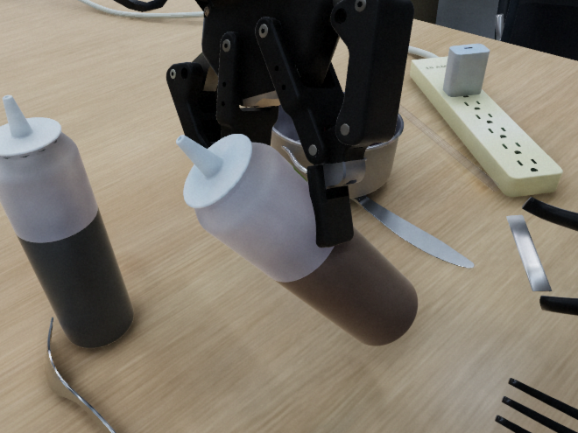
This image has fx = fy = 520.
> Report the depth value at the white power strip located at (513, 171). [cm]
approximately 45.7 centimeters
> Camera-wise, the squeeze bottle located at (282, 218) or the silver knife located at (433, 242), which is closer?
the squeeze bottle
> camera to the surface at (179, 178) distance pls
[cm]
approximately 50.8 centimeters
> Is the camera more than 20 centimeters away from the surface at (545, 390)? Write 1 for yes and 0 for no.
1
